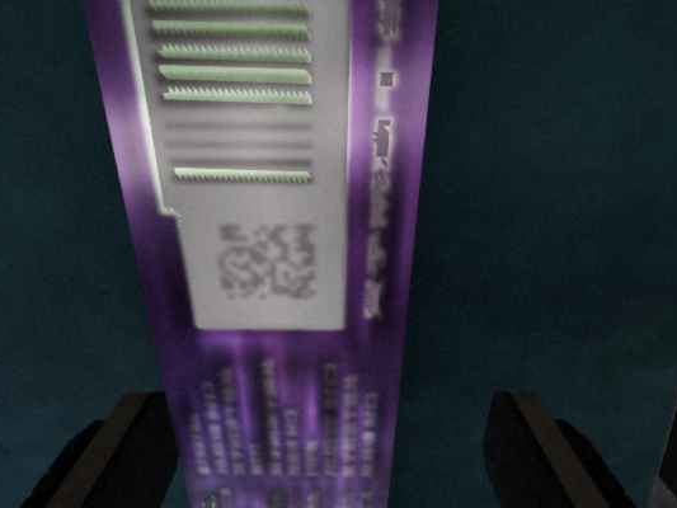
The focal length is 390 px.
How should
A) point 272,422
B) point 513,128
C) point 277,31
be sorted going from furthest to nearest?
point 513,128
point 272,422
point 277,31

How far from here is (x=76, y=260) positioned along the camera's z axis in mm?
112

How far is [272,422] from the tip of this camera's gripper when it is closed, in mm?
23

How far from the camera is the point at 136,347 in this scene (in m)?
0.124

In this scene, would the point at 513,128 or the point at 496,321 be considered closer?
the point at 513,128

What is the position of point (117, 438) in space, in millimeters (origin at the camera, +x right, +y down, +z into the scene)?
(-38, 32, 67)

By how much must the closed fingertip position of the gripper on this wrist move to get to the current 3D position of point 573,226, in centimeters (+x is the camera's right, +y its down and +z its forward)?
(6.6, -4.4, 2.2)

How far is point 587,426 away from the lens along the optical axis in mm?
136

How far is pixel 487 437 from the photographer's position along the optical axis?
85 mm

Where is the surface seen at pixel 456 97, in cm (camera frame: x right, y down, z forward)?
(2.8, -3.8, 9.3)

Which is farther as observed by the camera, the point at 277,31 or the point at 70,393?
the point at 70,393

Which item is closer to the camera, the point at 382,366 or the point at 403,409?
the point at 382,366

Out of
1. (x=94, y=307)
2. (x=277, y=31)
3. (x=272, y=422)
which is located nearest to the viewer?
(x=277, y=31)

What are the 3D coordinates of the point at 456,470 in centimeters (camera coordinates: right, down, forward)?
(4.4, 8.1, 14.5)

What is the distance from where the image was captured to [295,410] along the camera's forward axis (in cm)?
6.4

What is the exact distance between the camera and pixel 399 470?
0.478ft

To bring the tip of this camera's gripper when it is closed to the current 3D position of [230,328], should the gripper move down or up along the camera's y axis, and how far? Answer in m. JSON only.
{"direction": "up", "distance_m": 0.025}

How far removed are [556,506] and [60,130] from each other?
12.9 cm

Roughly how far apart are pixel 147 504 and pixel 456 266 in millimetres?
91

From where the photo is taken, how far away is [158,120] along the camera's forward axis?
45 millimetres

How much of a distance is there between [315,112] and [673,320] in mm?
133

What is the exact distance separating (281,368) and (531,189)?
8.1cm

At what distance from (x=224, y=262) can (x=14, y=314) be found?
10.8cm

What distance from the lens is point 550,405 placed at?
132 millimetres

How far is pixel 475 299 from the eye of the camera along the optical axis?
0.379 feet

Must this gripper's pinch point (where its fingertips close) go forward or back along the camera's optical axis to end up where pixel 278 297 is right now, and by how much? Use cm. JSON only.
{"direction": "back", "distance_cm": 2.9}

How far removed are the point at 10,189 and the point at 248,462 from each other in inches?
3.77
